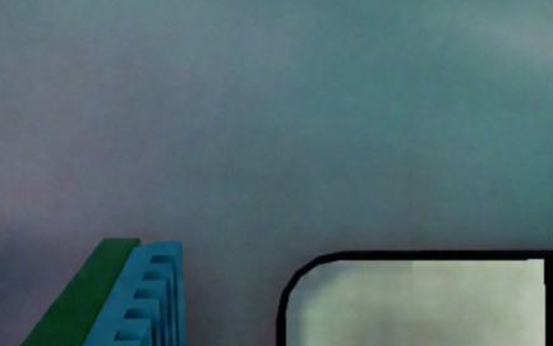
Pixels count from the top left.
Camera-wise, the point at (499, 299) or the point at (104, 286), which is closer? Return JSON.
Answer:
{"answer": "point at (104, 286)"}
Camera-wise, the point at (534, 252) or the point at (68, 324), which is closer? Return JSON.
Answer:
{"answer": "point at (68, 324)"}
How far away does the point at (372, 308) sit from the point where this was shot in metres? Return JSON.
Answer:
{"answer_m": 0.138}
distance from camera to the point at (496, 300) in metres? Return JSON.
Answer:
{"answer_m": 0.137}
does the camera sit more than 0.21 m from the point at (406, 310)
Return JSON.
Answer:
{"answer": false}
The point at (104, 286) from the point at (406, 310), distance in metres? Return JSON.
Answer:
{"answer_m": 0.060}
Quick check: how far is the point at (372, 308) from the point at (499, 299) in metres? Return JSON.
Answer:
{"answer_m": 0.016}
